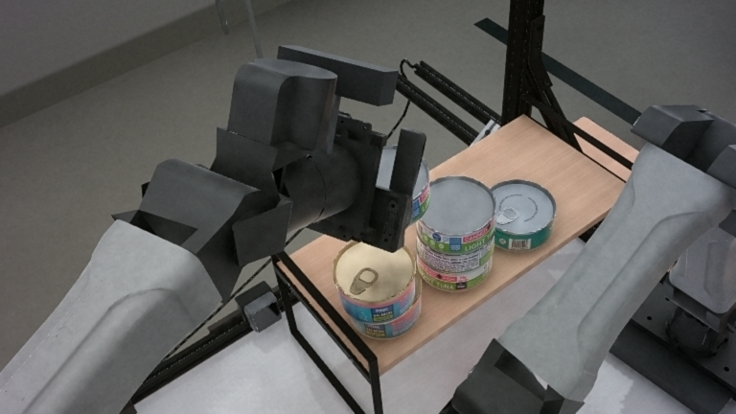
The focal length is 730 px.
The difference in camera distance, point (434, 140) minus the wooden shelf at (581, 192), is 60.3in.
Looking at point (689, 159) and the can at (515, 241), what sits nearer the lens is point (689, 159).
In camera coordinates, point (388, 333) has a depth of 30.0in.
